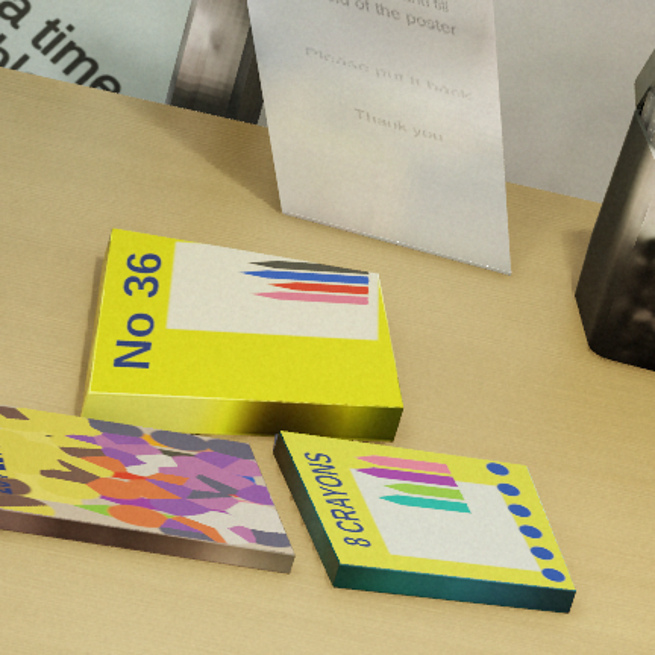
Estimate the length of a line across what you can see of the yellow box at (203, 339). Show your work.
Actual size ≈ 19.7 cm
Edges: (94, 322), (396, 369)
Size in the image = √((396 − 94)² + (369 − 322)²) = 306 px
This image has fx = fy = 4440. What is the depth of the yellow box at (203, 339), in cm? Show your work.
Depth = focal length × actual size / size in the image = 4440 × 19.7 / 306 = 285.8 cm
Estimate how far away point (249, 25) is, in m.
3.142
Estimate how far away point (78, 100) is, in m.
3.105
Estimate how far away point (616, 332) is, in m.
2.968
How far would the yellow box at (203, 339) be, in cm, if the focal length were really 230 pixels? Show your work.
Depth = focal length × actual size / size in the image = 230 × 19.7 / 306 = 14.8 cm
